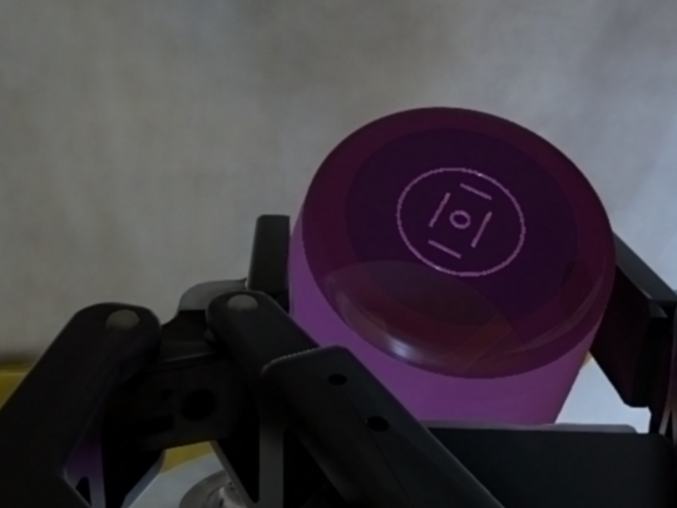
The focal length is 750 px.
- depth of the spot at (x=113, y=271): 25.9cm
- the spot at (x=102, y=141) camera range: 21.4cm
- viewer distance to the spot at (x=263, y=378): 10.0cm
- the spot at (x=340, y=137) behind the spot at (x=125, y=59) (depth): 3.3cm
- the spot at (x=117, y=113) depth (from camera): 20.7cm
- the spot at (x=122, y=128) z distance from camera: 21.1cm
